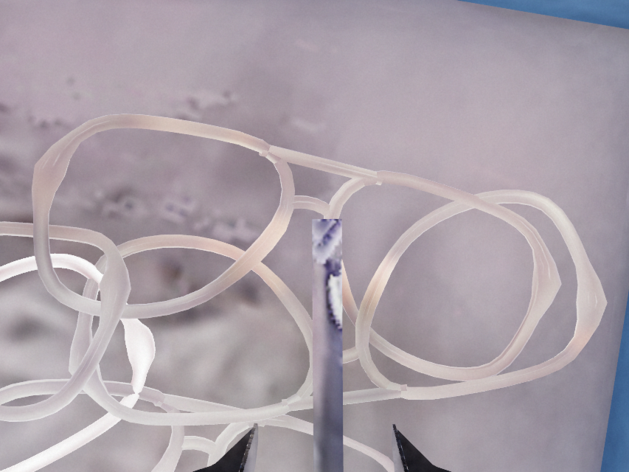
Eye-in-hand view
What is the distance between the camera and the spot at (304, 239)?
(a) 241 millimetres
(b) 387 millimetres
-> a
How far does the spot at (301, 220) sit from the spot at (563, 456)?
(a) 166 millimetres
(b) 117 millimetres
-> b
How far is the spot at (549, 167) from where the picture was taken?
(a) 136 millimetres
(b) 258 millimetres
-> b
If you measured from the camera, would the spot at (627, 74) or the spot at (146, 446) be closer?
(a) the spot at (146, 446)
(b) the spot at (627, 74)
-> a
